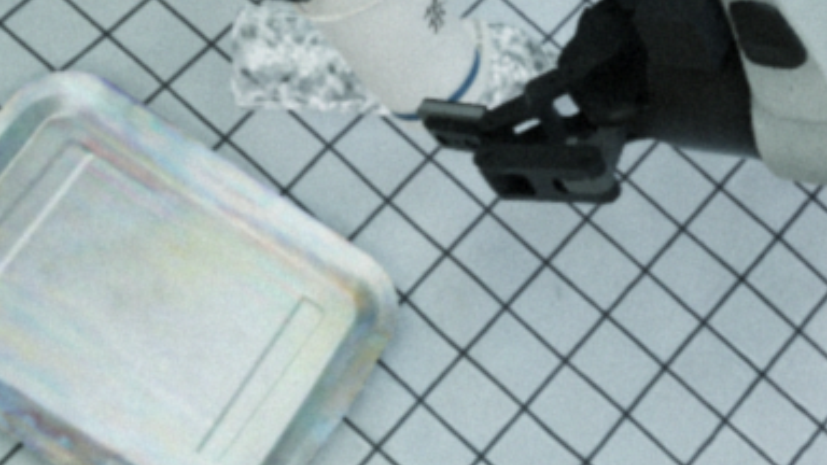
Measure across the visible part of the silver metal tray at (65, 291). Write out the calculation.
Actual size ≈ 19.2 cm
Opposite edges: (32, 449), (227, 159)
Apparent size = √((227 − 32)² + (449 − 159)²) = 349 px
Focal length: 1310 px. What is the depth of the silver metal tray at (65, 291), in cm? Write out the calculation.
Distance from the camera = focal length × actual size ÷ apparent size = 1310 × 19.2 ÷ 349 = 72.1 cm
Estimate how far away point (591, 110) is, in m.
0.535
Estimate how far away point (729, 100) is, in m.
0.493
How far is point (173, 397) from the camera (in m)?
0.714
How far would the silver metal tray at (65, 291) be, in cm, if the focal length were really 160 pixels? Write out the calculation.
Distance from the camera = focal length × actual size ÷ apparent size = 160 × 19.2 ÷ 349 = 8.8 cm
